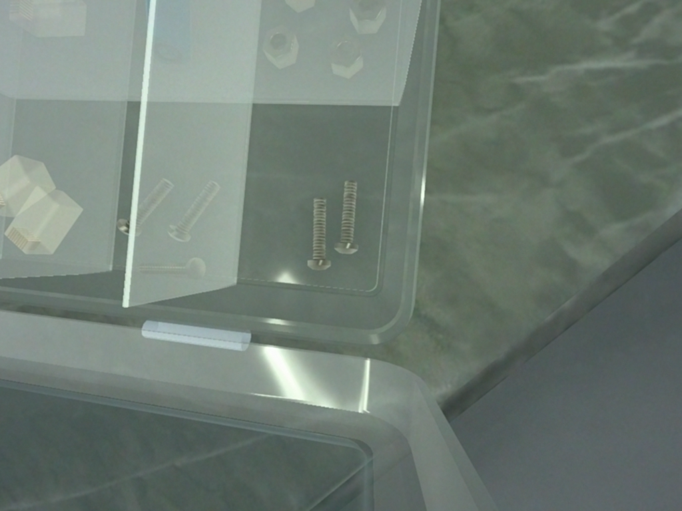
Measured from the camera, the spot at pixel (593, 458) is 3 inches away.
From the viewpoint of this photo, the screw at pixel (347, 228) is 3 inches away.
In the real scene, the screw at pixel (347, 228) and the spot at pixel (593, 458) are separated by 4 inches, point to point.
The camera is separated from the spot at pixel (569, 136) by 3 inches.
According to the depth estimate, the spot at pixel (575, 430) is 3 inches from the camera.
